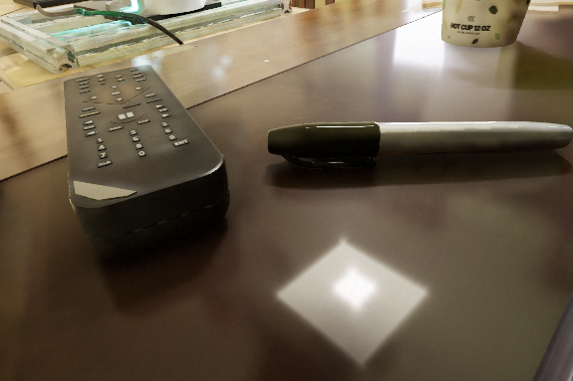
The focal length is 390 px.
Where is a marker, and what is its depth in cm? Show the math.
Position in the image: (394, 144)
Endpoints: (379, 139), (572, 137)
Apparent span = sqrt((572 - 379)**2 + (139 - 137)**2) = 193 px
Actual span ~ 8.5 cm
Distance = focal length * actual span / apparent span = 390 * 8.5 / 193 = 17.2 cm
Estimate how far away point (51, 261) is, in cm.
14.4
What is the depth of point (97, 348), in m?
0.11
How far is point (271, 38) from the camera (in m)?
0.50
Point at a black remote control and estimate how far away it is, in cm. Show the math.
Position in the image: (126, 184)
Endpoints: (67, 173), (215, 145)
Apparent span = sqrt((215 - 67)**2 + (173 - 145)**2) = 151 px
Actual span ~ 5.5 cm
Distance = focal length * actual span / apparent span = 390 * 5.5 / 151 = 14.2 cm
